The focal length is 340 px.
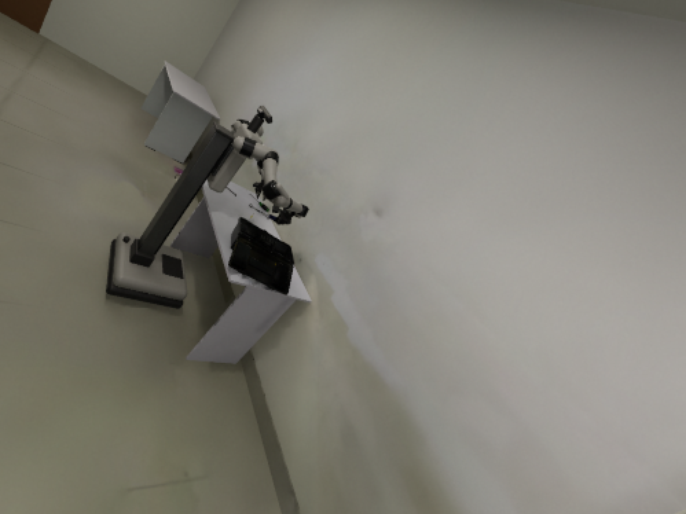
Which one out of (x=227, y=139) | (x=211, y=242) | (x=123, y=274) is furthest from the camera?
(x=211, y=242)

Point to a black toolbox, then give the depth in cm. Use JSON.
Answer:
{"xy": [267, 271], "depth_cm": 189.2}

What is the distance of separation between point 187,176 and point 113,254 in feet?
2.63

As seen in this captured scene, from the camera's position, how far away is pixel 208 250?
2.92m

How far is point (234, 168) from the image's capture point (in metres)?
1.88

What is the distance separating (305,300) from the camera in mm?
2087

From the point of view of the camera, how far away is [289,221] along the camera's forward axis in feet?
6.74

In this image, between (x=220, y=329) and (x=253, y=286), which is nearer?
(x=253, y=286)

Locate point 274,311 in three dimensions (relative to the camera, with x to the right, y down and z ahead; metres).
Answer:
(-0.430, 0.341, 2.118)

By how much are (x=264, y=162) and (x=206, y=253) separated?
59.36 inches

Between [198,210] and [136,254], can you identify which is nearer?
[136,254]

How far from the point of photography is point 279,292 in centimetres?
188.4

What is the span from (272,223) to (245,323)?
0.86 meters

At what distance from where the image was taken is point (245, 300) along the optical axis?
192.1 centimetres

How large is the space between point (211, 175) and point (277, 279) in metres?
0.74

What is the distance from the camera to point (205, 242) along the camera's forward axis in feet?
9.33

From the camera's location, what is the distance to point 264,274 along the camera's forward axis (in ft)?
6.21

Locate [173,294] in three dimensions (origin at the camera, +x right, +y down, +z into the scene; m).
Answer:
(-1.104, 0.253, 2.127)
